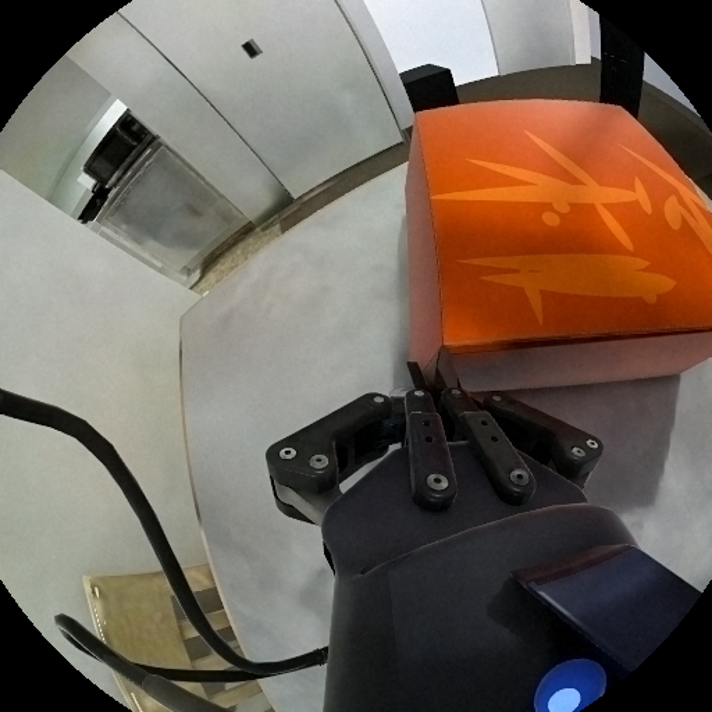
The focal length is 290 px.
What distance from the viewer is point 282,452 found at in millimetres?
84

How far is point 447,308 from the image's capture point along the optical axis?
11.8 cm

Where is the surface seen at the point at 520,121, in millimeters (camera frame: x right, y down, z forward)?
(118, -168, 135)

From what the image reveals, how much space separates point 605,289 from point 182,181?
1930mm

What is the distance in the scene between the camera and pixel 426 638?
24 mm

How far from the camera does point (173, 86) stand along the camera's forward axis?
755mm

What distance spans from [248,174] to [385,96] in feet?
3.022

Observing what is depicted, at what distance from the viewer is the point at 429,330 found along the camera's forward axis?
0.470ft

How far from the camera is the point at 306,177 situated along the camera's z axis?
5.026 feet

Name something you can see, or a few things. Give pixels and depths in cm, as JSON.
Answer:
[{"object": "orange box", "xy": [516, 213], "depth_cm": 11.7}]

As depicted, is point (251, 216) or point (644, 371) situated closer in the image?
point (644, 371)

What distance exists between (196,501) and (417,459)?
1.036 feet

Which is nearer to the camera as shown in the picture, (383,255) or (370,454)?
(370,454)

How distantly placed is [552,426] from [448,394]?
0.157 feet

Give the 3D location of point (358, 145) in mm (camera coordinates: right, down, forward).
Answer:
(13, -1268, 1423)

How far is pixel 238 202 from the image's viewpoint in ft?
4.999

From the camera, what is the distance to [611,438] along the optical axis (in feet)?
0.470
